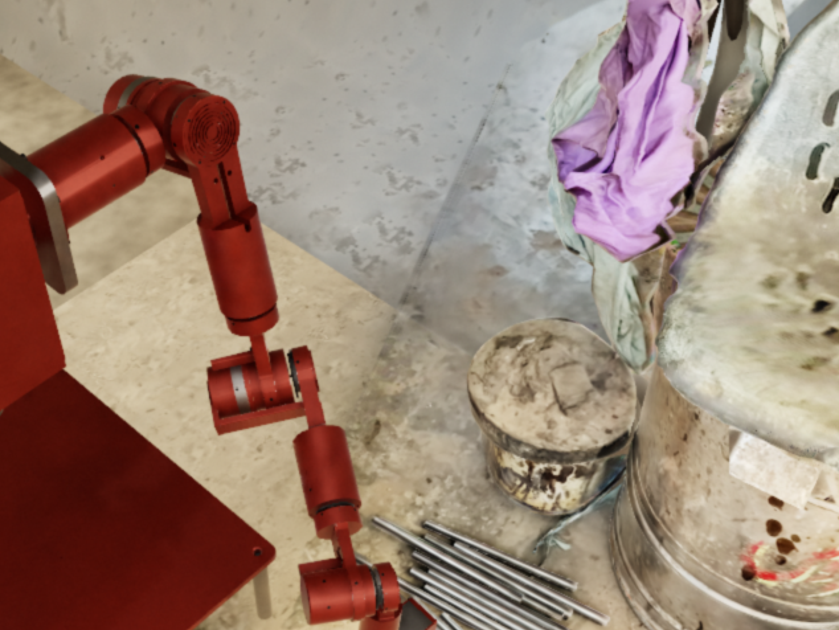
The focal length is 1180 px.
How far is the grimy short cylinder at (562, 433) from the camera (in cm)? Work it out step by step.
True span ≈ 27.8 cm
Edge pixels: (530, 319), (583, 506)
Span in the image = √((583 − 530)² + (506 − 319)²) = 194 px
Depth = focal length × true span ÷ span in the image = 1180 × 27.8 ÷ 194 = 169.1 cm
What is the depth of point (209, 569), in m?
1.380
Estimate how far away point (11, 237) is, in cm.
104.8
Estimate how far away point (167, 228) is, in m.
2.227
